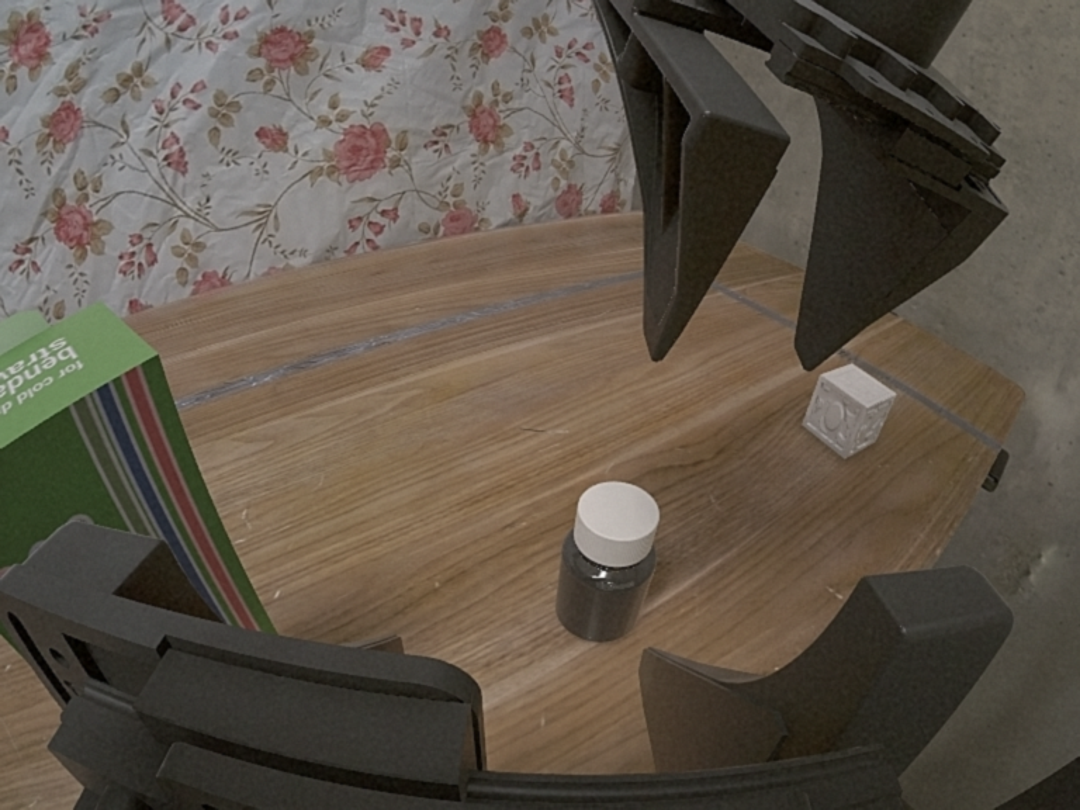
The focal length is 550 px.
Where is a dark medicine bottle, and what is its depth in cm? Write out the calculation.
Pixel: (606, 602)
Edge pixels: (558, 578), (645, 597)
Apparent size = sqrt((645 - 558)**2 + (597 - 578)**2) = 89 px
Real size ~ 4.3 cm
Distance from the camera = focal length * real size / apparent size = 550 * 4.3 / 89 = 26.6 cm
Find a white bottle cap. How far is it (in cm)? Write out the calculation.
Pixel: (603, 511)
Edge pixels: (576, 514), (655, 534)
Apparent size = sqrt((655 - 576)**2 + (534 - 514)**2) = 81 px
Real size ~ 3.6 cm
Distance from the camera = focal length * real size / apparent size = 550 * 3.6 / 81 = 24.4 cm
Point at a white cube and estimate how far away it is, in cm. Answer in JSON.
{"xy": [851, 397], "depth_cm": 38.5}
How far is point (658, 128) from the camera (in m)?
0.139
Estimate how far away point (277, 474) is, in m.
0.358
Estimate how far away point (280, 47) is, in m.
0.531
